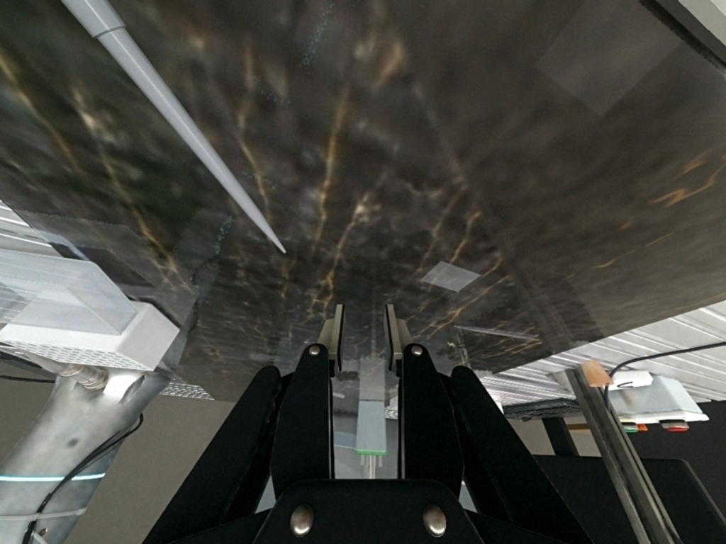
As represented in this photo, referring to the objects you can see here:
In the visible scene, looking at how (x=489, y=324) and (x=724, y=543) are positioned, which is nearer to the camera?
(x=489, y=324)

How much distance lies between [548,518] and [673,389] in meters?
0.594

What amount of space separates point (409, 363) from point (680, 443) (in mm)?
1651

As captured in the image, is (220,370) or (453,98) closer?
(453,98)

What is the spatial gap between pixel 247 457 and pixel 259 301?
199 millimetres

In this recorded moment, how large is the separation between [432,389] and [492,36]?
140 mm

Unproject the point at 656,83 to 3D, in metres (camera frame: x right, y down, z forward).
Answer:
(0.125, -0.080, 0.095)

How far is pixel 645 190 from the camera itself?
0.132m

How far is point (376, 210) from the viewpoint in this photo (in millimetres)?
151

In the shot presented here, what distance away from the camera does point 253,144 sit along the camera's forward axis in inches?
4.78

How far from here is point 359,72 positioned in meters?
0.097

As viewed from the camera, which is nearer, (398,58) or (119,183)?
(398,58)

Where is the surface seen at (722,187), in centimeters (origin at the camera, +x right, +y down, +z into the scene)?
(20.7, -4.9, 12.9)

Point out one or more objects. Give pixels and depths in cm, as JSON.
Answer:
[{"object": "keyboard", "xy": [559, 408], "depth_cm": 57.0}, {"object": "white pipette tip box", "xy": [60, 291], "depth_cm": 22.8}, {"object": "pipette tip holder", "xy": [363, 444], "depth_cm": 64.7}]

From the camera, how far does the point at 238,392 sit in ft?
2.344

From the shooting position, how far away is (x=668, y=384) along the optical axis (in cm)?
38.6

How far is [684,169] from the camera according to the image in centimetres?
12.2

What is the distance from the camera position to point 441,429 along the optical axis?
78mm
